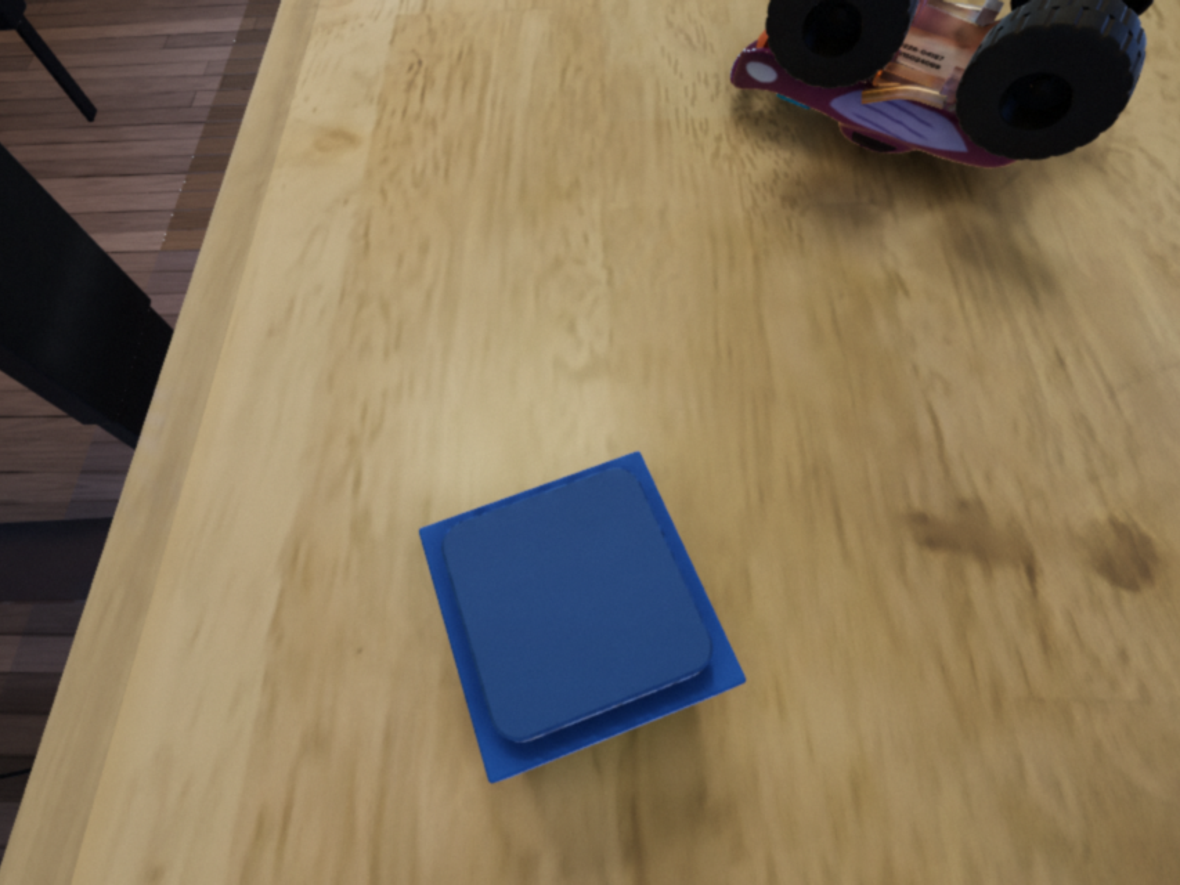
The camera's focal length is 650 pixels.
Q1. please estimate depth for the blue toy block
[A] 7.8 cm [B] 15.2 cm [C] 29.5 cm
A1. A

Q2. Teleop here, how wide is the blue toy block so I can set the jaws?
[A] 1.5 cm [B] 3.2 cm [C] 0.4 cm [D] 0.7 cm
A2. B

